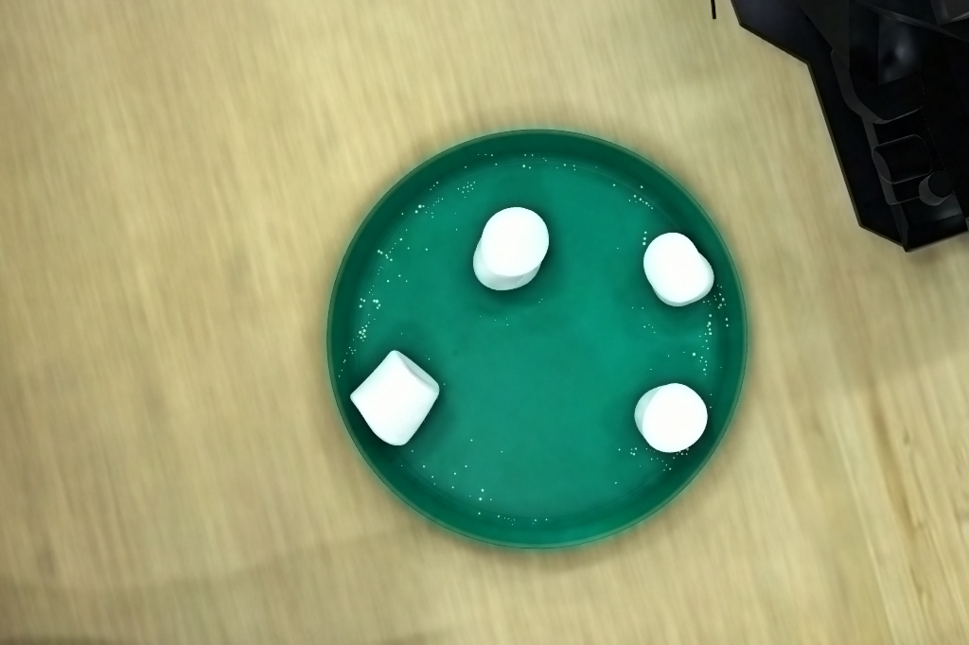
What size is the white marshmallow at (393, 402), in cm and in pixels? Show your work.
Real size ≈ 3.6 cm
Edges: (370, 427), (423, 370)
Size in pixels = sqrt((423 - 370)^2 + (427 - 370)^2) = 78 px
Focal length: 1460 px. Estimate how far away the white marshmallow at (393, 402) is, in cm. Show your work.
Depth = focal length * real size / size in pixels = 1460 * 3.6 / 78 = 67.4 cm
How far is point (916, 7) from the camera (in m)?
0.598
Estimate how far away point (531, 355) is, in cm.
65.8
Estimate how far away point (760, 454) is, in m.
0.666
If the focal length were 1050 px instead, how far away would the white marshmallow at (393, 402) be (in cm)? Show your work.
Depth = focal length * real size / size in pixels = 1050 * 3.6 / 78 = 48.5 cm
